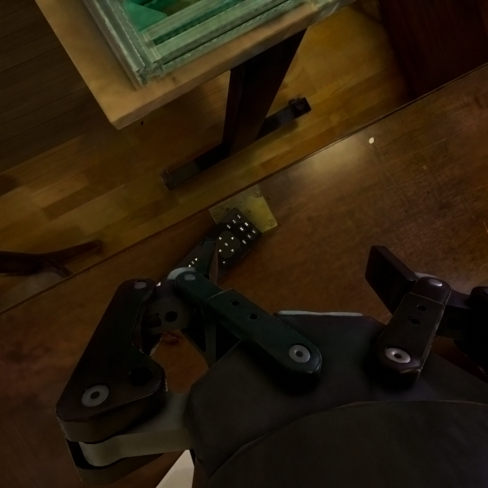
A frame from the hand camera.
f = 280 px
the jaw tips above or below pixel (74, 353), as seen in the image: Above
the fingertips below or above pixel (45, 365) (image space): Above
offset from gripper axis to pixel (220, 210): Left 6 centimetres; down 5 centimetres
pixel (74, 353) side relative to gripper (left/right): Left
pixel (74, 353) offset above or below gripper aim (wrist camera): Down 22 centimetres
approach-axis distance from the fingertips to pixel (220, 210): 23 centimetres
